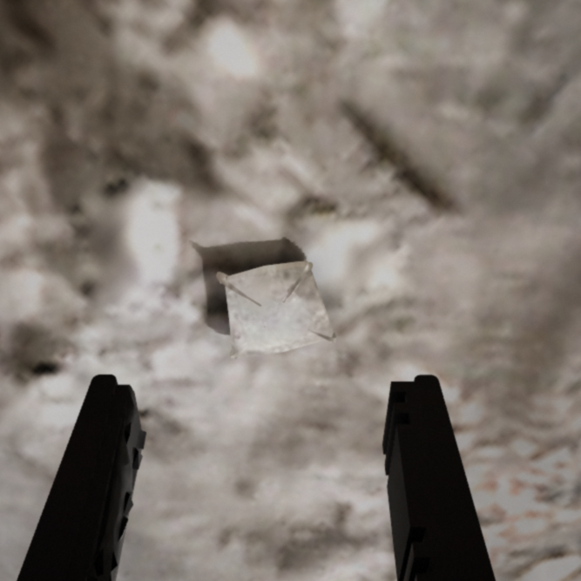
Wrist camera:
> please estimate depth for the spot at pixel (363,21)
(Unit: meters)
Maybe 0.126 m.
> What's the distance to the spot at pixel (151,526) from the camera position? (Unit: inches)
6.6 in, roughly.
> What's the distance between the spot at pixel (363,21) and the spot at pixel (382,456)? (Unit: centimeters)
It comes to 9.4 cm.
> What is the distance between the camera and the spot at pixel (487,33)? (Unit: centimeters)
Close to 12.6 cm.
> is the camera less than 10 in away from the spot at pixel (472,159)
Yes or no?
Yes
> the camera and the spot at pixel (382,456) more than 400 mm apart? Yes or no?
No
